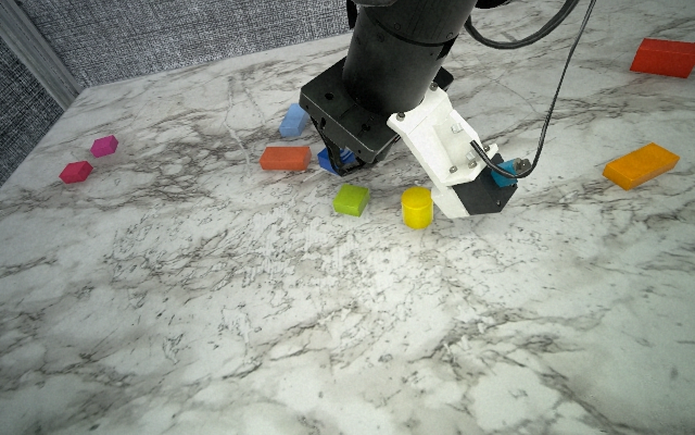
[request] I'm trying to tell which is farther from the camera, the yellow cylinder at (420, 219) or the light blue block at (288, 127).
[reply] the light blue block
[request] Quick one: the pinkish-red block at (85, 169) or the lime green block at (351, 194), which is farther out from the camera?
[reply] the pinkish-red block
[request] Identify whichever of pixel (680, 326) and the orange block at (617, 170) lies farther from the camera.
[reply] the orange block at (617, 170)
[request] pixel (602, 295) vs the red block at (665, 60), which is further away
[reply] the red block at (665, 60)
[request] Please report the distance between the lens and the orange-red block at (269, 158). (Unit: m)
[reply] around 0.457 m
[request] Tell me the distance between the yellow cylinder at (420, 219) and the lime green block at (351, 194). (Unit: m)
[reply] around 0.081 m
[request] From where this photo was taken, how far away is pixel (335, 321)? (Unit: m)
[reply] around 0.312 m
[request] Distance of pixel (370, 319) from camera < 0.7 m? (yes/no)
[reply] yes
